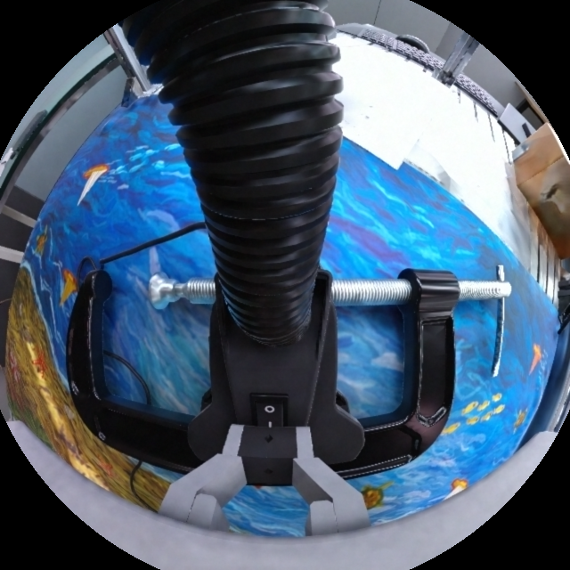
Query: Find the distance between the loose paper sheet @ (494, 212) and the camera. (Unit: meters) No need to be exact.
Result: approximately 0.15 m
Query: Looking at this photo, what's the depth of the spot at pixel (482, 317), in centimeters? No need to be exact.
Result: approximately 14 cm
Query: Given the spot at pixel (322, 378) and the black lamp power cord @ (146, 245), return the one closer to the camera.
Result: the spot at pixel (322, 378)
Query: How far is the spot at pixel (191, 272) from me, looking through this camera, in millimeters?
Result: approximately 141 mm
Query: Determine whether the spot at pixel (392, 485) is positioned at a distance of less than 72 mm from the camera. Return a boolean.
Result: false
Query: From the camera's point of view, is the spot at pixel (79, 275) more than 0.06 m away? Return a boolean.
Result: true
